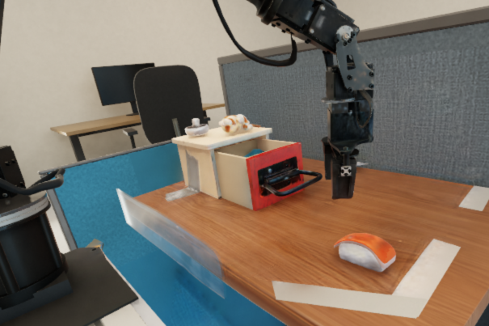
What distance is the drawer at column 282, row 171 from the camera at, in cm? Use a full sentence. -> The distance between the lens and the drawer at column 282, row 171 is 53.1 centimetres.
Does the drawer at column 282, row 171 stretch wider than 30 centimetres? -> No
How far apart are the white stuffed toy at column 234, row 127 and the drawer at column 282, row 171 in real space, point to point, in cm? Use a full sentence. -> A straight line from the white stuffed toy at column 234, row 127 to the drawer at column 282, row 171 would be 14.6 centimetres long.
